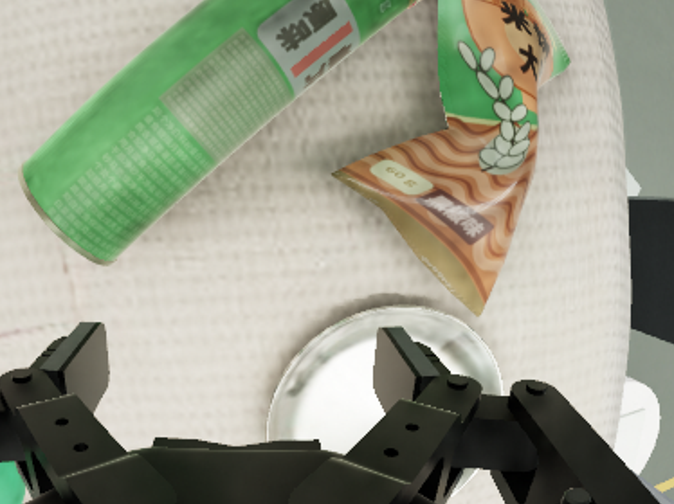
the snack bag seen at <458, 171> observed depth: 0.226 meters.
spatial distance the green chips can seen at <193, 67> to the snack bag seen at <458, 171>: 0.127 meters.
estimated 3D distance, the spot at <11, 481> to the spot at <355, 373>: 0.205 meters.
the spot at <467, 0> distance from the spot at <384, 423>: 0.228 meters.
